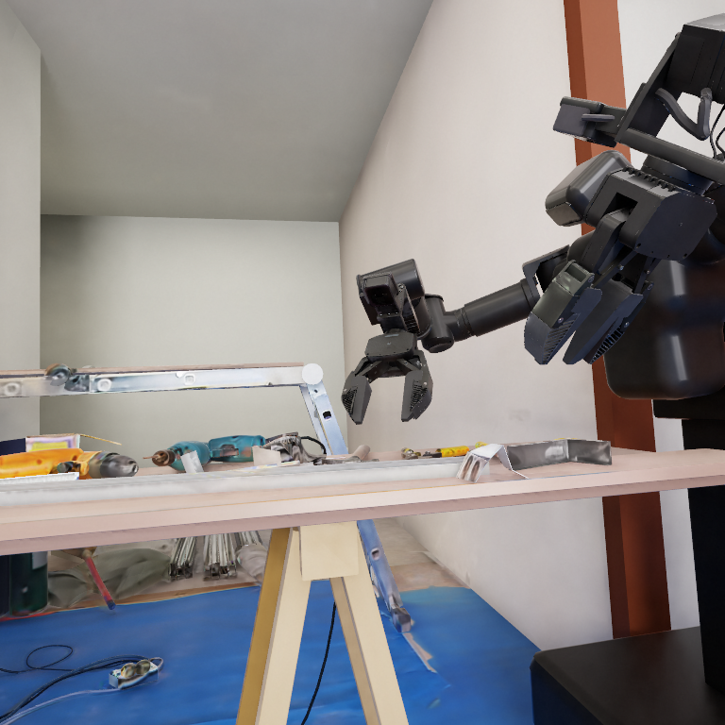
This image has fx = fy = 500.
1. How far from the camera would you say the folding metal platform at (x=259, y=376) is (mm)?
1857
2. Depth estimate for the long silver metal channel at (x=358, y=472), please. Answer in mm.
674
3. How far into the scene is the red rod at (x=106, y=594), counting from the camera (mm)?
2105
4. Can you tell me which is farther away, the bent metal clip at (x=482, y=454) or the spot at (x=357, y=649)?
spot at (x=357, y=649)
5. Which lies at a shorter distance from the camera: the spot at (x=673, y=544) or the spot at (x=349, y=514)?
spot at (x=349, y=514)
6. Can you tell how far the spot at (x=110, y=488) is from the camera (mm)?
637
